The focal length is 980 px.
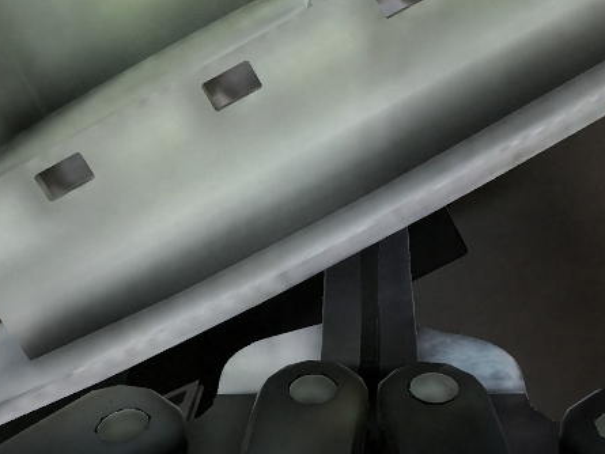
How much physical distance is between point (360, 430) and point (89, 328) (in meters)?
0.05

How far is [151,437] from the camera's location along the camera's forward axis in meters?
0.10

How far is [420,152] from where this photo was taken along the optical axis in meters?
0.13

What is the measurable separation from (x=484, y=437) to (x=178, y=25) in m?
0.10

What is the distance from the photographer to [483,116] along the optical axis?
5.13 inches

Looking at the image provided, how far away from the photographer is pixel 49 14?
171mm

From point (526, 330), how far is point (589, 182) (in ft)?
0.59

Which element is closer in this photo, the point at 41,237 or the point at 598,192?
the point at 41,237

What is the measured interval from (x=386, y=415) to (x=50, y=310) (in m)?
0.06

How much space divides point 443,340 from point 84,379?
4.5 centimetres

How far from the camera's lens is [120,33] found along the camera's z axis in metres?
0.17

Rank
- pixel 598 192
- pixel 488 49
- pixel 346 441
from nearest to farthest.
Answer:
pixel 346 441
pixel 488 49
pixel 598 192

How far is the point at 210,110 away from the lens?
0.13 meters

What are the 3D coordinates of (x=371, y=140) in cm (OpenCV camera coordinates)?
(0.9, -1.2, 13.1)

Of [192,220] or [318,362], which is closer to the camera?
[318,362]

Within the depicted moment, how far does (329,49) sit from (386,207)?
0.02 metres

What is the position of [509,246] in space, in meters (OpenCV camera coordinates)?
(0.224, 0.021, 1.056)

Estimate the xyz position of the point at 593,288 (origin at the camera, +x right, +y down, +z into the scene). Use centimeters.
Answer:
(32.2, 6.9, 107.4)

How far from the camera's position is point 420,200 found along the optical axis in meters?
0.12

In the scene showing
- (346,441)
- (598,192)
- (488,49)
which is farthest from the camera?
(598,192)

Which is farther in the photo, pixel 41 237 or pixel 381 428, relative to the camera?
pixel 41 237

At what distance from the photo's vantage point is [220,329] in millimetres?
966

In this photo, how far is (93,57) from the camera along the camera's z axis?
6.84 inches
